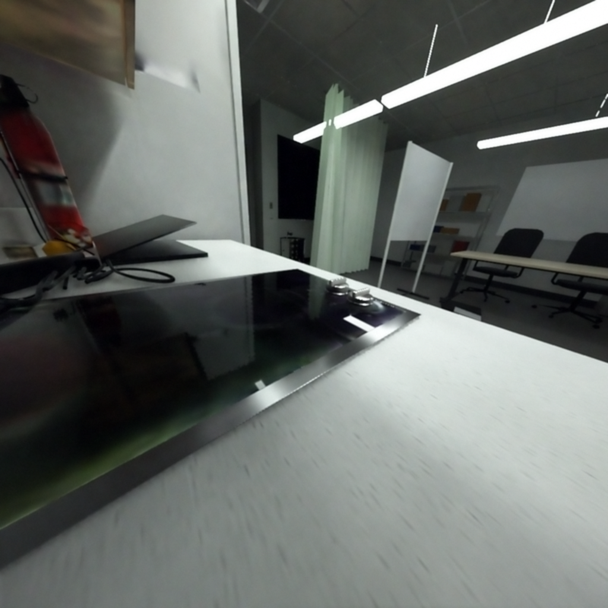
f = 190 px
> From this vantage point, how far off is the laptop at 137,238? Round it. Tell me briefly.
The depth is 48 centimetres.
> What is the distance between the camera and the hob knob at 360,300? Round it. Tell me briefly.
Looks like 29 centimetres.
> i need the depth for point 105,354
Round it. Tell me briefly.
Estimated at 16 centimetres.
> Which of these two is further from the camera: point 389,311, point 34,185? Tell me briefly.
Point 34,185, it's more distant.
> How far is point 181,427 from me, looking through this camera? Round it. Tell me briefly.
It's 11 centimetres away.
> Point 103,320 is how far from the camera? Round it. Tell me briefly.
Close to 21 centimetres.
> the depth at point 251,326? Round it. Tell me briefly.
Depth: 22 centimetres.
